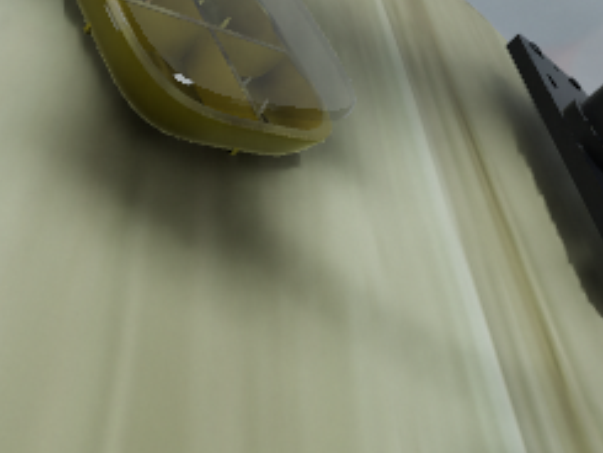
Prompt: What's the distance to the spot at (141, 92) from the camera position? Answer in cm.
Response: approximately 18.3 cm

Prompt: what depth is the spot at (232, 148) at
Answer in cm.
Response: approximately 20.5 cm

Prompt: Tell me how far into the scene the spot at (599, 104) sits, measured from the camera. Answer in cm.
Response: approximately 37.0 cm

